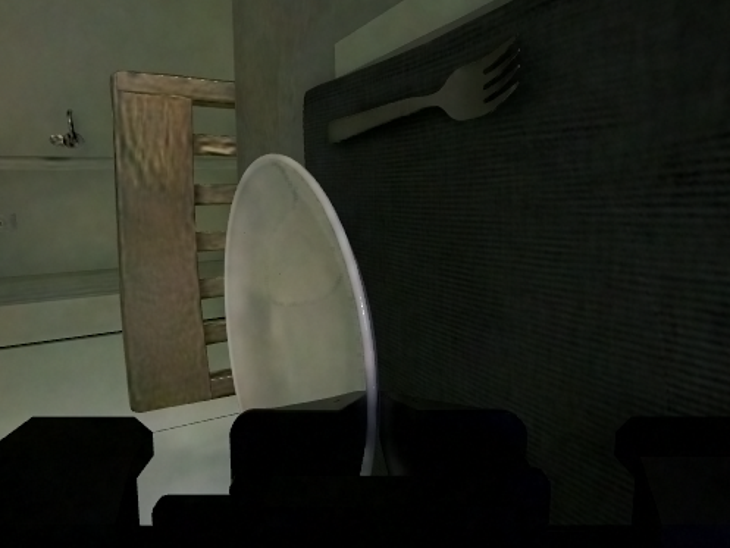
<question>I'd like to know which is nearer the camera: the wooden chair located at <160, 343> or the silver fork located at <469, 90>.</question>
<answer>silver fork</answer>
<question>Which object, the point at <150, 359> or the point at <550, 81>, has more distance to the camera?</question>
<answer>point at <150, 359></answer>
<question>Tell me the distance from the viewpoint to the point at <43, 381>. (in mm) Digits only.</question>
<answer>1627</answer>
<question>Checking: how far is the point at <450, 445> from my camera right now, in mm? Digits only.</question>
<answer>135</answer>
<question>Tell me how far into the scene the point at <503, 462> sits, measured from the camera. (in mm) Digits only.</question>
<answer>128</answer>
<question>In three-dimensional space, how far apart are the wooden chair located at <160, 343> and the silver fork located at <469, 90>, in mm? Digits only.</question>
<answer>548</answer>
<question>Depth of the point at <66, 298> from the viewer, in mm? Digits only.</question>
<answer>1617</answer>
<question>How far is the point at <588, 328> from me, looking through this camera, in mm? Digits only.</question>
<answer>190</answer>
